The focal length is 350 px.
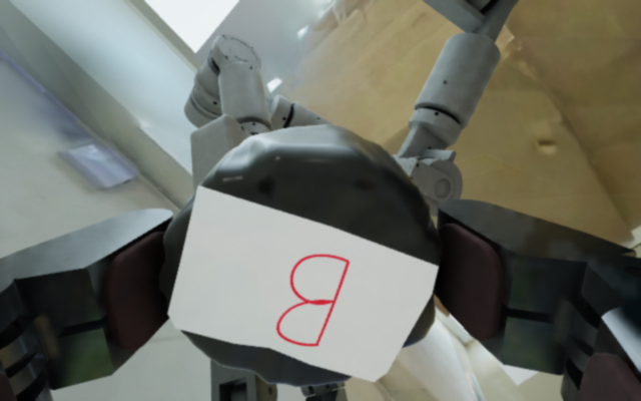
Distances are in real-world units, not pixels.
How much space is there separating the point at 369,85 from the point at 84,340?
90.8 cm

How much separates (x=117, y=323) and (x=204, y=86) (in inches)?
16.97

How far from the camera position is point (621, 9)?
0.845 m

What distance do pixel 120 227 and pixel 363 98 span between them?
87.4 centimetres

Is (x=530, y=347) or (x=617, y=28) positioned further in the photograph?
(x=617, y=28)

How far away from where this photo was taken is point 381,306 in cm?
10.7

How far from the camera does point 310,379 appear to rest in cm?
12.1

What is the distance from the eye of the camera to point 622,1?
2.753ft

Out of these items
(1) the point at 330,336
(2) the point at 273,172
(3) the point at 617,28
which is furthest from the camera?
(3) the point at 617,28

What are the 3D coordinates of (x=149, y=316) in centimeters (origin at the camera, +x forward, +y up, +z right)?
(10.7, -3.5, -5.2)

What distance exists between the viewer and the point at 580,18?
85.8 centimetres

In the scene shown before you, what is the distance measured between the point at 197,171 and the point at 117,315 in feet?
0.720

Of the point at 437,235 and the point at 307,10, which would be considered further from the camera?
the point at 307,10

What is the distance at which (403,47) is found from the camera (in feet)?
2.868

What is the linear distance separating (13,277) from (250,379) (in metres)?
0.165

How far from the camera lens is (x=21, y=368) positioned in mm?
79

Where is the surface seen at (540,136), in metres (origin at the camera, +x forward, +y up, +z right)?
(0.913, 0.166, 0.573)

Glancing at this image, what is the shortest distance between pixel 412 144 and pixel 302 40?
53.1cm

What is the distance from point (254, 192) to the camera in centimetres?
9.5

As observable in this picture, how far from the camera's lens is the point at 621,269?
0.247ft

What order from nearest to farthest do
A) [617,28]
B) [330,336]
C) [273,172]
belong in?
1. [273,172]
2. [330,336]
3. [617,28]

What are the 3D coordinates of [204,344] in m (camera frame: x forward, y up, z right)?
(0.114, -0.047, -0.038)
